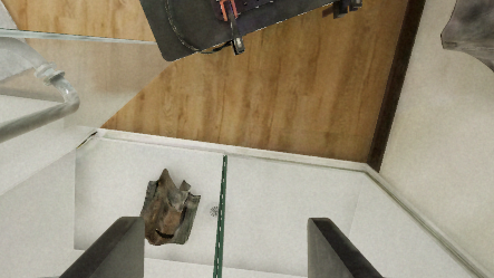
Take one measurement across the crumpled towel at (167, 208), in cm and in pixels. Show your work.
Real size: about 27.7 cm
Edges: (144, 202), (195, 216)
Size in the image = sqrt((195 - 144)^2 + (216 - 202)^2) = 53 px
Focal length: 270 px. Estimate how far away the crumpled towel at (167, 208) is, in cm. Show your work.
Distance = focal length * real size / size in the image = 270 * 27.7 / 53 = 141.1 cm
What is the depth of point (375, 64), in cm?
130.5
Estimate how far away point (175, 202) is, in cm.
131.7
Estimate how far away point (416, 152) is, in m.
1.07
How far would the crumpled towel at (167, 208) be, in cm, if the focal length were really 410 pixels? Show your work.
Distance = focal length * real size / size in the image = 410 * 27.7 / 53 = 214.3 cm
